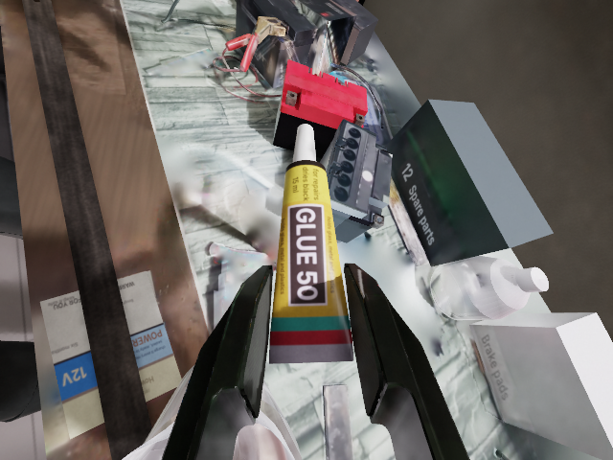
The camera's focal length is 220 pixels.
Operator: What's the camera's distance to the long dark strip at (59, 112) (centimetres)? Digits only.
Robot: 25.7
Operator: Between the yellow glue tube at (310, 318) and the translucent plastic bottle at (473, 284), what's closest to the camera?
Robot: yellow glue tube
